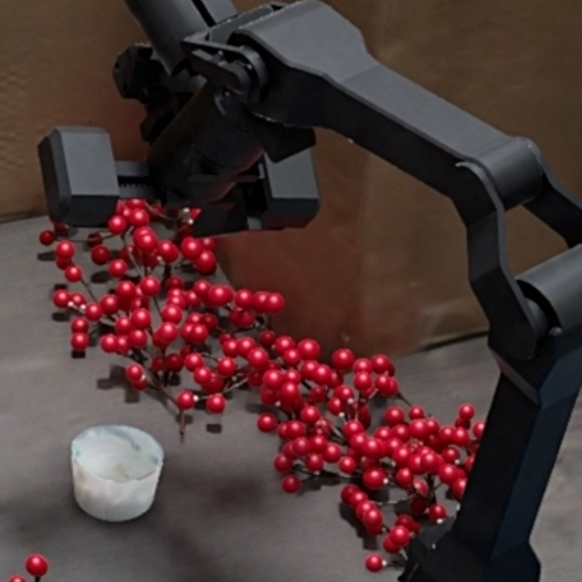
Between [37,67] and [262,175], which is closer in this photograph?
[262,175]

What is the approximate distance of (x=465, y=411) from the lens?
9.181ft

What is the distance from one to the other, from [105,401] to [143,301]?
0.08 meters

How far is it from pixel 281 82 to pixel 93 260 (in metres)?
0.54

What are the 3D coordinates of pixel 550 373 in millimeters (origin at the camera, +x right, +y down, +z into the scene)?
(151, 48, 2353)

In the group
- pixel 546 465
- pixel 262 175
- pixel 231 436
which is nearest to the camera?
pixel 546 465

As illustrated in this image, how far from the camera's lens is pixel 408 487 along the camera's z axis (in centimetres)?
278.7

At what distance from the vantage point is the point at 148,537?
275.3 cm

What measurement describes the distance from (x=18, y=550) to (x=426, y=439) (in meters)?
0.30

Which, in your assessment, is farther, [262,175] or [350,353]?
[350,353]

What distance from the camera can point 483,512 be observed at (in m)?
2.47

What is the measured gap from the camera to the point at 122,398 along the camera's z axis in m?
2.87

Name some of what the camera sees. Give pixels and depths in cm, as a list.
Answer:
- small white cup (122, 485): 274.1 cm

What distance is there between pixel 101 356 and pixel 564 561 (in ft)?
1.24

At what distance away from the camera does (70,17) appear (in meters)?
2.94

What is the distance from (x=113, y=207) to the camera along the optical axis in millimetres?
2581

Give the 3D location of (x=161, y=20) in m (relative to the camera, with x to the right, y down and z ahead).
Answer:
(-0.081, -0.169, 2.530)

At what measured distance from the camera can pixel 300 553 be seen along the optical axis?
2.75 meters
